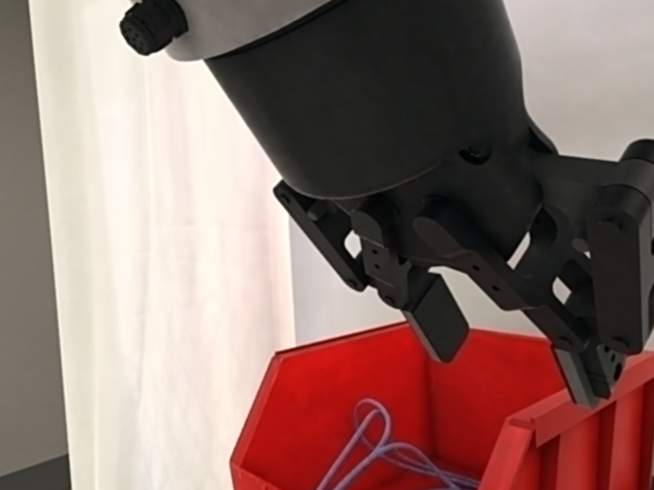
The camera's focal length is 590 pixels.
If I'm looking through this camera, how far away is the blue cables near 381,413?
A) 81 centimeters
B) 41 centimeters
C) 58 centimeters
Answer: B)
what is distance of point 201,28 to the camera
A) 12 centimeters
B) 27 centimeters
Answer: A)
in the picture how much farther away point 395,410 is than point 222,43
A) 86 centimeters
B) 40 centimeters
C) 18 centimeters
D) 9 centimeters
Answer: B)
